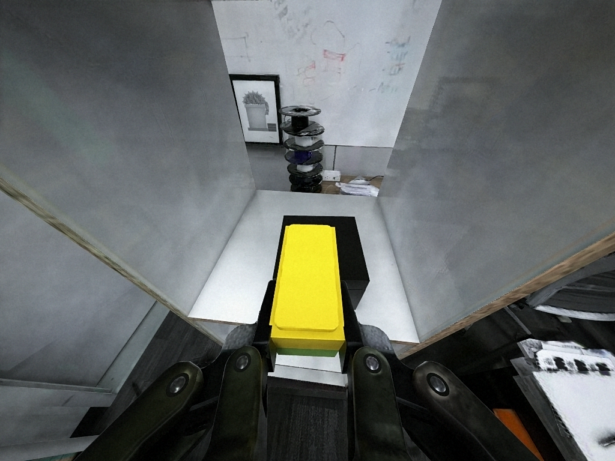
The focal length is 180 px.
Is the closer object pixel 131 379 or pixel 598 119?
pixel 598 119

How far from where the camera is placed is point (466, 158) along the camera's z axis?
161 millimetres

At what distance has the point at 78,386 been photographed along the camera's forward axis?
2.833 feet

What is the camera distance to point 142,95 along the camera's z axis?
156 mm

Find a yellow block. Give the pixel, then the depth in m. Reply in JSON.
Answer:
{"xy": [307, 272], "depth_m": 0.089}

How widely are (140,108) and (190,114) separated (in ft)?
0.21

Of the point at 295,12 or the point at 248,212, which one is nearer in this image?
the point at 248,212

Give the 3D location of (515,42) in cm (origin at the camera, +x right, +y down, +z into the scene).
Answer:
(14.4, -13.0, 12.5)

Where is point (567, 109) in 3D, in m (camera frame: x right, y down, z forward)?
(0.137, -0.064, 0.095)

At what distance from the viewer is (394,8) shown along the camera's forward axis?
718 mm

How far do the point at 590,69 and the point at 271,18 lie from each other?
3.659 feet

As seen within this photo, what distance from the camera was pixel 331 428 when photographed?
35.81 inches

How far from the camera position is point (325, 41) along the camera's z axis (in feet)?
2.64

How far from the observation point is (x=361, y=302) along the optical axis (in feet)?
0.80

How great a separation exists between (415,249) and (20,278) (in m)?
1.39

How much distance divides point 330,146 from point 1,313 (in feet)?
5.28

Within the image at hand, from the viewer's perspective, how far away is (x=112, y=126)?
0.446ft

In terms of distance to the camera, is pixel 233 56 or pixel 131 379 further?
pixel 131 379

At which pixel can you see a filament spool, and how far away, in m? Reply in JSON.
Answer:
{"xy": [292, 155], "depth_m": 0.979}
